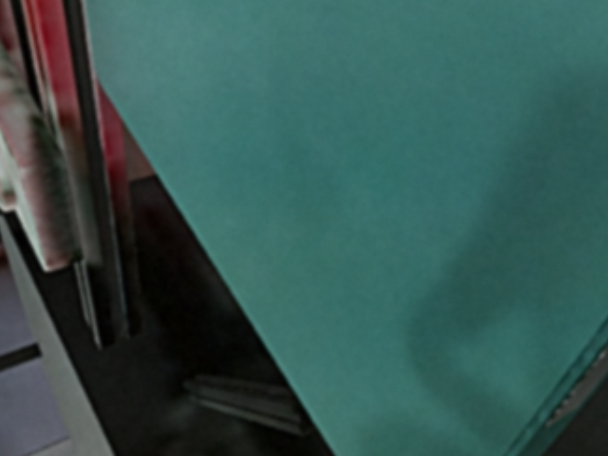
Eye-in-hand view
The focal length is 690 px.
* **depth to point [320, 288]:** 17.3 centimeters
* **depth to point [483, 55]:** 9.8 centimeters
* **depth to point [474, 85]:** 10.2 centimeters
